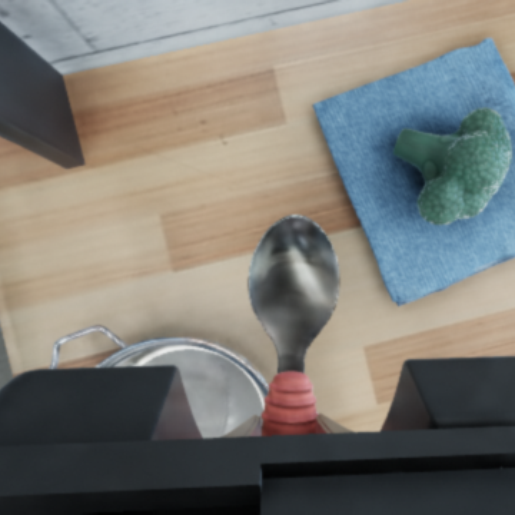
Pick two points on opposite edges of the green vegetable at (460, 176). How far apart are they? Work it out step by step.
Physical size ≈ 4.0 cm
Edges: (449, 134), (472, 217)
Size in the image = √((472 − 449)² + (217 − 134)²) = 86 px
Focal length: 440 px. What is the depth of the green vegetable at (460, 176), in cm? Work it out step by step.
Distance from the camera = focal length × physical size ÷ size in the image = 440 × 4.0 ÷ 86 = 20.5 cm
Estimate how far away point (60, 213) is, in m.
0.221
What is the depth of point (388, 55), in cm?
22.8
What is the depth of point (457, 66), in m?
0.223
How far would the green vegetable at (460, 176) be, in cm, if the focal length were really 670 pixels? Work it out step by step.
Distance from the camera = focal length × physical size ÷ size in the image = 670 × 4.0 ÷ 86 = 31.2 cm
